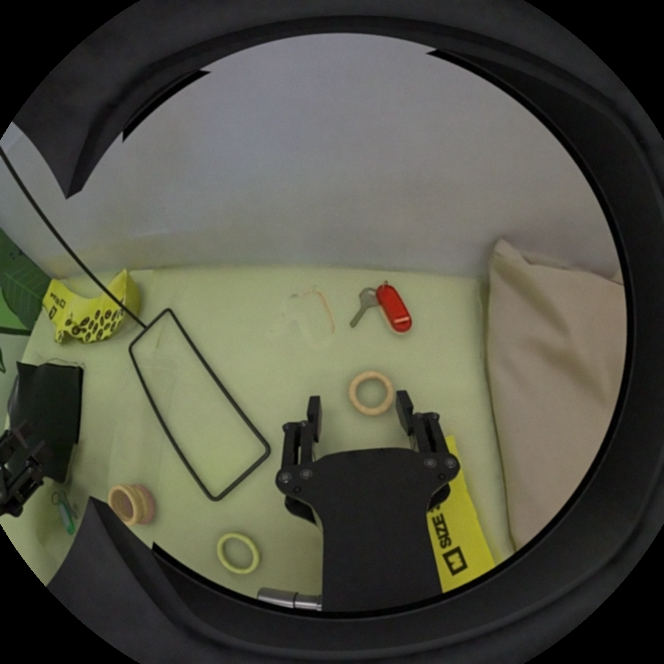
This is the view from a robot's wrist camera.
Between the yellow dotted sock at 104,312 and the beige ring at 136,517, the distance is 26.1 cm.
Behind the black wire rack at 266,447, at a greater camera distance, sits the yellow dotted sock at 104,312, by 6.6 cm.
The camera depth at the red key tag at 401,316 is 24.5 cm.
As for the surface at 438,495 and the surface at 464,507, the farther away is the surface at 464,507.
